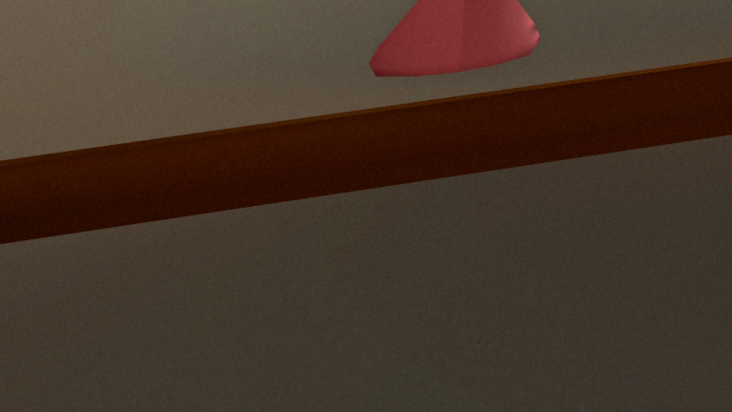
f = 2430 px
From where this photo was taken, how far away is the pink thread cone at [464, 29], in centimetres?
=> about 49.6 centimetres
From where this photo was taken, how far away is the spot at pixel [392, 49], in centimetres?
=> about 49.6 centimetres
From where this photo was taken, how far away is the spot at pixel [526, 17], in centimetres?
=> about 50.0 centimetres
From where this photo was taken, how far away is the spot at pixel [503, 26], in centimetres?
=> about 49.8 centimetres
From where this photo was taken, how far away is the spot at pixel [459, 34], in centimetres?
=> about 49.6 centimetres
From where this photo was taken, how far away is the spot at pixel [522, 22], in centimetres?
=> about 50.0 centimetres
